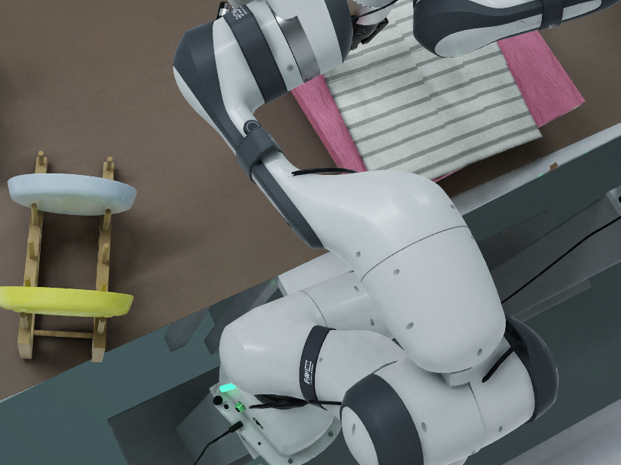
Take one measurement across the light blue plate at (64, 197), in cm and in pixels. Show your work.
Physical span ≈ 17.3 cm
Edge pixels: (9, 190), (134, 198)
Span in the image = √((134 - 9)² + (198 - 190)²) = 125 px
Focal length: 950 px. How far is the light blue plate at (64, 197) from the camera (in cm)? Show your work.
Depth = focal length × physical span / span in the image = 950 × 17.3 / 125 = 131.5 cm
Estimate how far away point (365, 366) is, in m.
1.05
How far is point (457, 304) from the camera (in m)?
0.81
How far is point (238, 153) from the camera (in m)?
0.91
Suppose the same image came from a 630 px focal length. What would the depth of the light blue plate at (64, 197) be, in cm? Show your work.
Depth = focal length × physical span / span in the image = 630 × 17.3 / 125 = 87.2 cm
